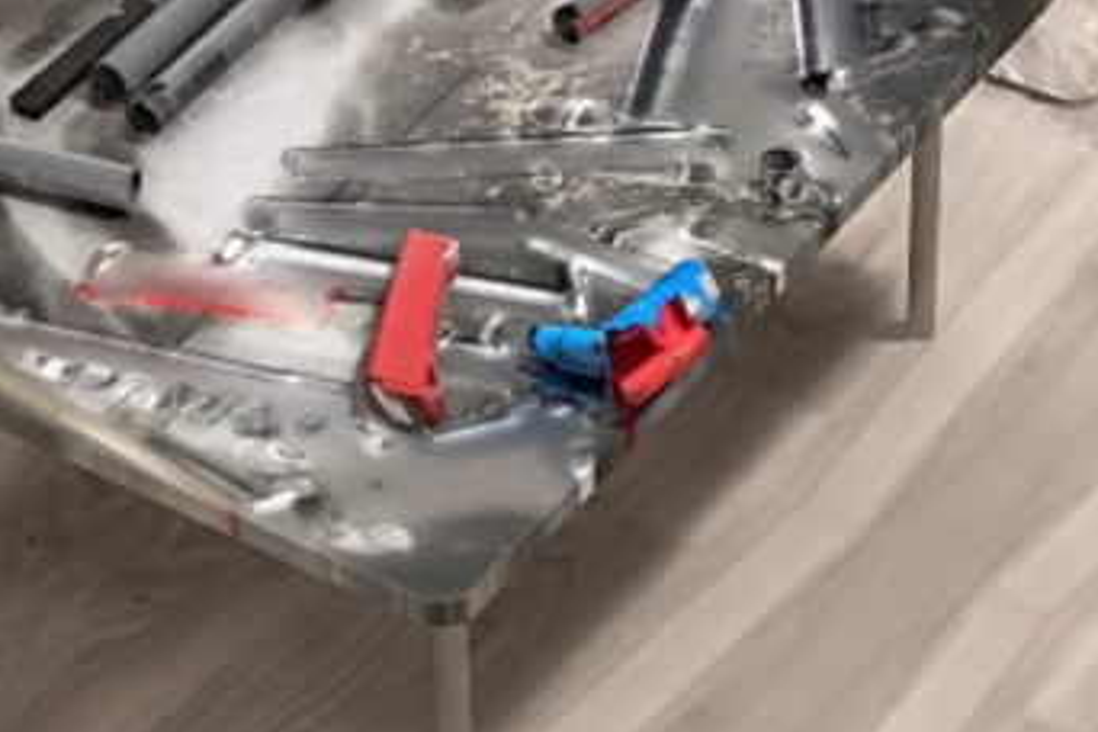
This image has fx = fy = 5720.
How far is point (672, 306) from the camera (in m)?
2.796
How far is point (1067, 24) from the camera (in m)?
3.312
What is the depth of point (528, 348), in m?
2.792
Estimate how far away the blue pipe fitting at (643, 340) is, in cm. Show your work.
Physical size ≈ 8.2 cm
Edges: (572, 372), (718, 308)
Size in the image = √((718 - 572)² + (372 - 308)²) = 159 px
Distance = focal length × physical size / size in the image = 5720 × 8.2 / 159 = 295.0 cm
